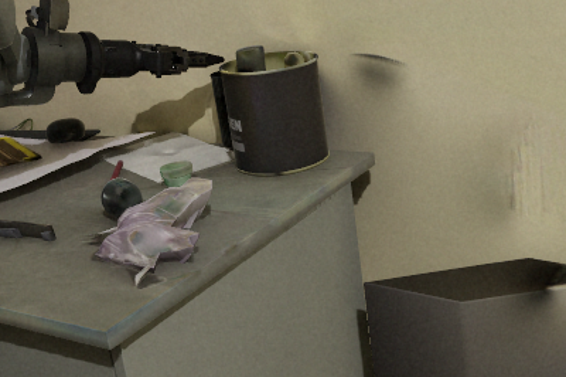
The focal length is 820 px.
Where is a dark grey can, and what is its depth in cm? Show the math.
Position in the image: (295, 129)
Endpoints: (229, 119), (322, 108)
Size in pixels = √((322 - 229)² + (119 - 108)²) = 94 px
Actual size ≈ 12.2 cm
Depth = focal length · actual size / size in pixels = 820 · 12.2 / 94 = 106.4 cm
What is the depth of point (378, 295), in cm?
101.2
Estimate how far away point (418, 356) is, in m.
1.008
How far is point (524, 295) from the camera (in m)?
0.953
